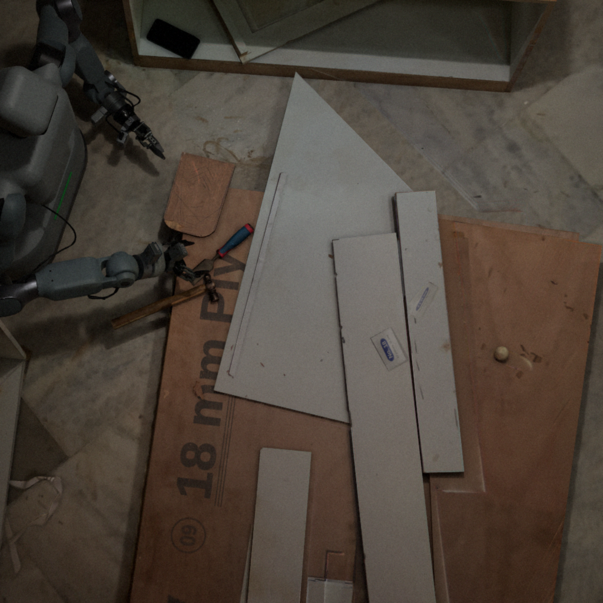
(1) Checking: how far is the spot at pixel x=140, y=266 from my camera right now? In metres, please. No need to be exact.
Solution: Approximately 4.2 meters.
(2) depth from camera for the white narrow board at x=424, y=345
In metres, please. No need to be exact.
Solution: Approximately 4.4 meters.
(3) Give the depth of the spot at pixel x=483, y=266 relative to the camera. In metres, please. No need to be exact.
Solution: Approximately 4.5 meters.
(4) What distance is there between the chisel at x=228, y=247 and the white narrow board at x=424, y=345? In metres, please. No need to be exact.
Solution: Approximately 0.7 meters.
(5) Estimate depth: the spot at pixel x=315, y=564. In metres, please. No need to be exact.
Solution: Approximately 4.3 meters.
(6) the camera and the chisel at x=228, y=247 less than 6 meters apart? (Y/N)
Solution: Y.
(7) depth of the spot at pixel x=469, y=152
In metres, please. No need to be exact.
Solution: Approximately 4.8 meters.
(8) Tell me the distance from the viewpoint to the spot at pixel x=383, y=483. In metres, please. No need to be exact.
Solution: Approximately 4.3 meters.
